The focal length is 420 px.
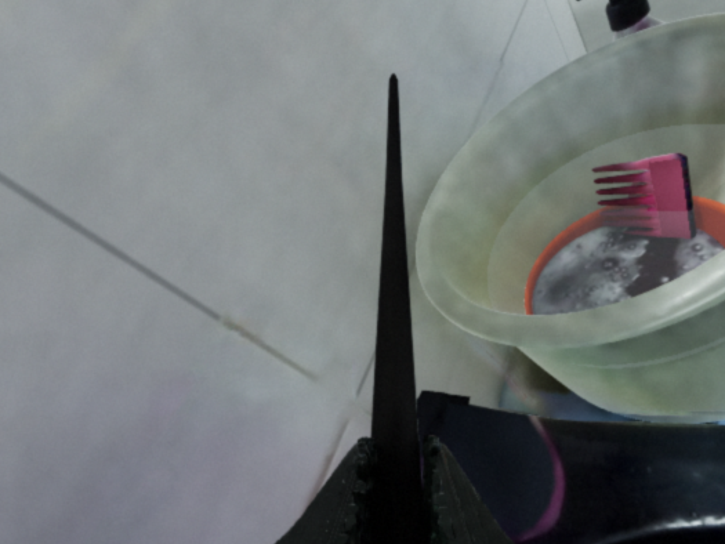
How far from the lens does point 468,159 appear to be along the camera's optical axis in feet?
1.105

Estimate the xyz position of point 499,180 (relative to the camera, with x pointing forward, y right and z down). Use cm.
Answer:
(35.1, 12.7, -7.7)

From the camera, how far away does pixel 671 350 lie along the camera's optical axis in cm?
19.7

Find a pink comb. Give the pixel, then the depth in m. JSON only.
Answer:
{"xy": [674, 167], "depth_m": 0.239}

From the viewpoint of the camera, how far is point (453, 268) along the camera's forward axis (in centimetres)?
30.1

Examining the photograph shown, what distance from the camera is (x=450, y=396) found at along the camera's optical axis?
293mm

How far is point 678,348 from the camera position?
0.195m

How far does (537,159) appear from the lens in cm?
35.0

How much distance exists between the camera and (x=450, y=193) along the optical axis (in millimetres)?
329

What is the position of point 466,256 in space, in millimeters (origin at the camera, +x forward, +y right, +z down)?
(326, 91, -11)

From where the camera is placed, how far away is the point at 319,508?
0.062 m
